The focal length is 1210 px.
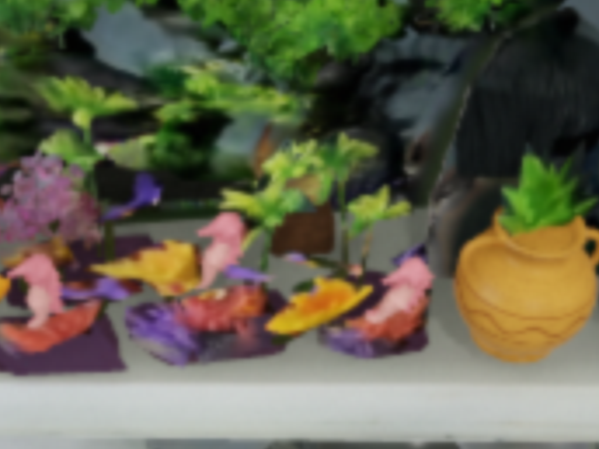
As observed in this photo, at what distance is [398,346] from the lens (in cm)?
63.7

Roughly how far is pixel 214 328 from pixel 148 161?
118 millimetres

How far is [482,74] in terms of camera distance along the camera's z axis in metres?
0.65

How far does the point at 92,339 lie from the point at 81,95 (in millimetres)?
127

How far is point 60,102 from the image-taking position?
61.7 centimetres

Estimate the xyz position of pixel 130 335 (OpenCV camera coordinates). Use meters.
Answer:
(-0.089, 0.059, 0.630)

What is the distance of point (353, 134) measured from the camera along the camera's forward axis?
689 millimetres

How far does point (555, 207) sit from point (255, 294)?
159 mm

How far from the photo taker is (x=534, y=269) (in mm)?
599

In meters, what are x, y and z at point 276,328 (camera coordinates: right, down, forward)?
(-0.012, 0.053, 0.612)

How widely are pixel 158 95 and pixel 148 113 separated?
0.044ft

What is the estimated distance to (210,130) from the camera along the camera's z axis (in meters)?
0.69

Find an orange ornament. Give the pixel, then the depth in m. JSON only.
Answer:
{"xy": [524, 308], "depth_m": 0.597}

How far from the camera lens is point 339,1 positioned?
566 millimetres

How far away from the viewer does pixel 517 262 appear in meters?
0.60
